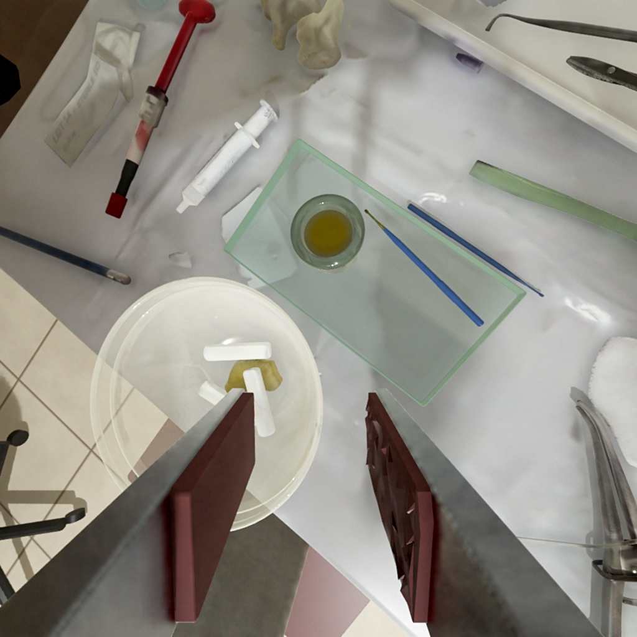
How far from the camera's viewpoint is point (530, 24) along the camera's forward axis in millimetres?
167

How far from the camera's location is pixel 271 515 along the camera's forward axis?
38.6 cm

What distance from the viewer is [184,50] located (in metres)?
0.202

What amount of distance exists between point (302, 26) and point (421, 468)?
0.759ft

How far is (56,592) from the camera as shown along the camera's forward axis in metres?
0.027

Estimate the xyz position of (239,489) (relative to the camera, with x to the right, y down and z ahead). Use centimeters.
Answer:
(-1.8, 3.9, 6.9)

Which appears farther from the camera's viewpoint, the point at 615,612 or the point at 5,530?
the point at 5,530

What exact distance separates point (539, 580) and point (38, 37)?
15.49 inches

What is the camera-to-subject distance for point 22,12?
235 mm

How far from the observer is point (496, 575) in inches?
1.14

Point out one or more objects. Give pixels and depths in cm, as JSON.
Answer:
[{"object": "green spoon", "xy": [613, 224], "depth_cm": 15.6}, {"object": "blue applicator stick", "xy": [427, 217], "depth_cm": 17.1}, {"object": "red plunger syringe", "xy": [151, 112], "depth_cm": 19.7}, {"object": "metal clamp forceps", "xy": [603, 479], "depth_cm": 14.6}, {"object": "small glass dish", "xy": [333, 237], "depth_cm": 14.9}]

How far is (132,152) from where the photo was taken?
0.199 m

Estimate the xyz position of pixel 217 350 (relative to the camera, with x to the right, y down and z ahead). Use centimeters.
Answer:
(-5.9, 1.9, 17.5)

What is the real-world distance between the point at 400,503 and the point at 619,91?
235 mm

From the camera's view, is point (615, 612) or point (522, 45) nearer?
point (615, 612)

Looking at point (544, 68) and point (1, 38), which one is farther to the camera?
point (1, 38)

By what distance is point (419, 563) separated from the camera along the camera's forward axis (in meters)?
0.042

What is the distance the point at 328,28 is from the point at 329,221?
12.1 cm
